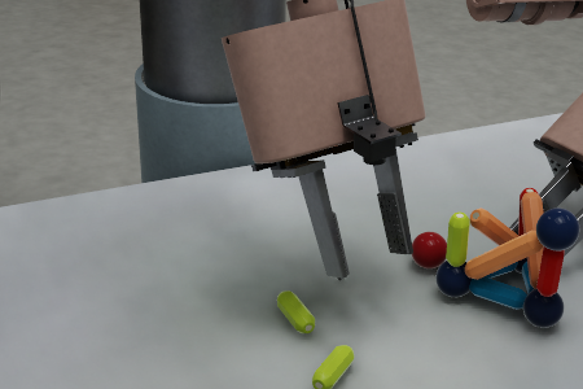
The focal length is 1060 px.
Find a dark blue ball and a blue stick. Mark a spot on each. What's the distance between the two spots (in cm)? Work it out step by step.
Dark blue ball: pixel (562, 235), depth ~ 82.5 cm
Blue stick: pixel (490, 285), depth ~ 90.8 cm
Difference across the image ~ 5.9 cm
Depth difference = 90.8 - 82.5 = 8.3 cm
Total distance = sqrt(difference across the image**2 + depth difference**2) = sqrt(5.9**2 + 8.3**2) = 10.2 cm
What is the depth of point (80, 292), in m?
0.920
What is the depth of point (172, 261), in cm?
96.8
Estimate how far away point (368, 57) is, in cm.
79.5
